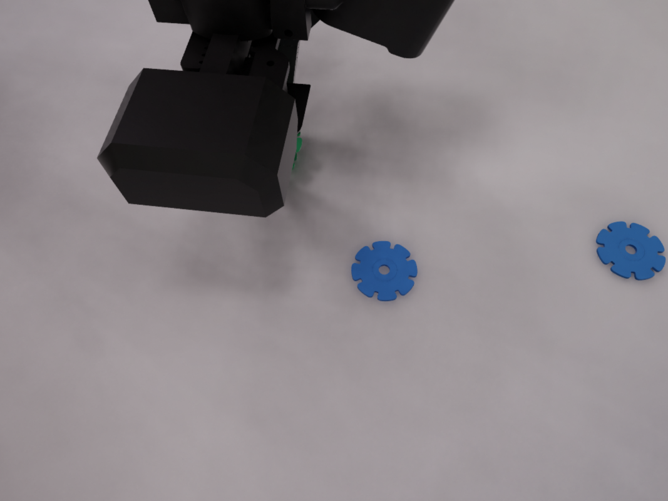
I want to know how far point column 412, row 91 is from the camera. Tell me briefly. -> I'd say 31.6 centimetres.
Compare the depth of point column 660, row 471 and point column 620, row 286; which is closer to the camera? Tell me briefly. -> Closer: point column 660, row 471
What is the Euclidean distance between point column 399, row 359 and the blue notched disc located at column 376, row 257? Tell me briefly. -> I'd say 5.3 centimetres.
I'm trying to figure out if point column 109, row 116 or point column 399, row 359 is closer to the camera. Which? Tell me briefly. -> Point column 399, row 359, I think.
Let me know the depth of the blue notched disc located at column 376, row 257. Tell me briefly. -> Roughly 26.0 centimetres.
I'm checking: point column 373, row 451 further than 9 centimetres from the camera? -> Yes.
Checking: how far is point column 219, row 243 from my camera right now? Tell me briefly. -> Approximately 27.0 centimetres.
